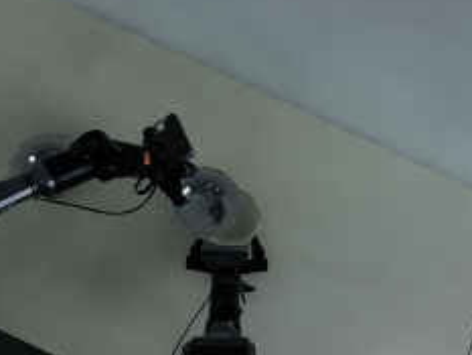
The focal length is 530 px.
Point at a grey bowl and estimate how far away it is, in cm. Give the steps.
Pixel: (205, 189)
Edges: (174, 225), (234, 184)
Size in the image = sqrt((234 - 174)^2 + (225 - 184)^2) = 73 px
True size: about 14.0 cm
Distance from the camera = focal length * true size / size in the image = 530 * 14.0 / 73 = 101.6 cm
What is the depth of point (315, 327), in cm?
109.7
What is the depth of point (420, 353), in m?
1.110
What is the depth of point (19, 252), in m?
1.063
